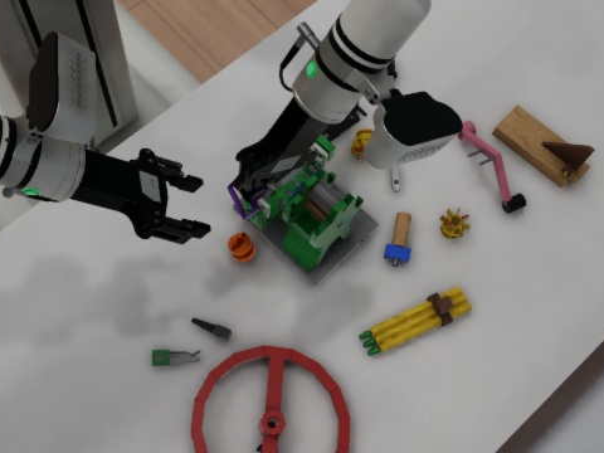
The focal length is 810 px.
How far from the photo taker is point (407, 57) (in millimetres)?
1105

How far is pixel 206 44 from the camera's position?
197.3cm

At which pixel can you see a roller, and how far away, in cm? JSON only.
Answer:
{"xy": [326, 194], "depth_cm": 85.8}

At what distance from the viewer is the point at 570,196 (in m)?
1.039

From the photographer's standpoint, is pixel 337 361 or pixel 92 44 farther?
pixel 92 44

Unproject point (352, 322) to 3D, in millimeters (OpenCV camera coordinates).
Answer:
(60, 114, 954)

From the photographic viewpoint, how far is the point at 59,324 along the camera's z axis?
0.929 metres

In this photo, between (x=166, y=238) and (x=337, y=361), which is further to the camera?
(x=337, y=361)

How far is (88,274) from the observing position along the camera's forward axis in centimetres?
95.4

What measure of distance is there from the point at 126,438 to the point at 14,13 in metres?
0.568

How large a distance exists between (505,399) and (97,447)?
1.516ft

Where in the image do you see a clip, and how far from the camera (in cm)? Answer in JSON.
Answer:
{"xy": [156, 363], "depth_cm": 91.2}

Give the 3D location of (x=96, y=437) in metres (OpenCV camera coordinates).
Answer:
(-0.227, 0.233, 0.883)

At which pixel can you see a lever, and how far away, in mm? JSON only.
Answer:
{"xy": [511, 205], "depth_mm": 1008}

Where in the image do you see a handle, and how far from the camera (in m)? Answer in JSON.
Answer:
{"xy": [400, 237], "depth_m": 0.980}

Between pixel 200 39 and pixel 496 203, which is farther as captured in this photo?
pixel 200 39

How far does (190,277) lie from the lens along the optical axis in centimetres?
96.2

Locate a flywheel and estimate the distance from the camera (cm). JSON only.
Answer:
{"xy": [269, 442], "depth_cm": 87.3}

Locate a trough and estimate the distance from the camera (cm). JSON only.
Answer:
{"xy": [516, 132], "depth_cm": 104.7}

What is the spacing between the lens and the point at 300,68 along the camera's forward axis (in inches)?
42.79

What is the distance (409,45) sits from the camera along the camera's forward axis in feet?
3.651

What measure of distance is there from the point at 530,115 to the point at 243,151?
0.473 meters

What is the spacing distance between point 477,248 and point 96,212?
47.2 centimetres
